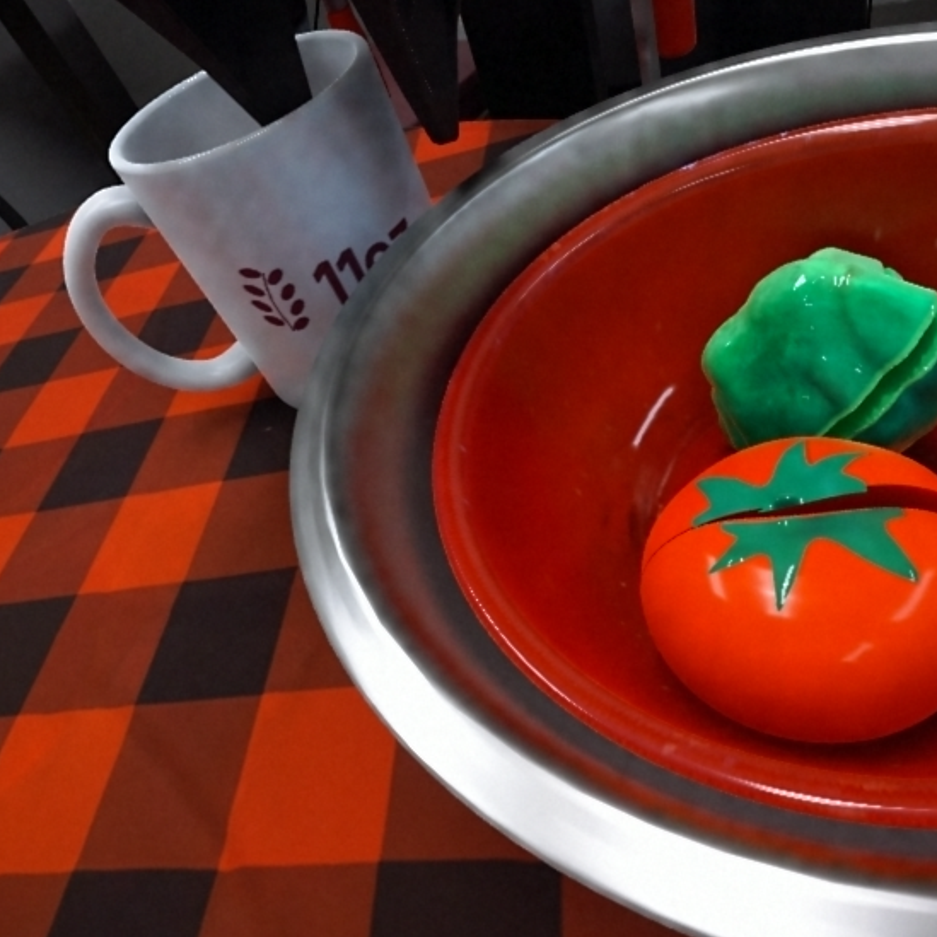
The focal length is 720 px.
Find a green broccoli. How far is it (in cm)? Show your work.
Location: (760, 379)
Opposite edges: (722, 430), (883, 268)
Span in pixels = √((883 - 722)² + (430 - 268)²) = 228 px
Actual span ≈ 5.0 cm
Distance = focal length × actual span / span in pixels = 720 × 5.0 / 228 = 15.8 cm
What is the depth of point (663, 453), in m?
0.199
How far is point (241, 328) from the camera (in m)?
0.234
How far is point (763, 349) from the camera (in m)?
0.155
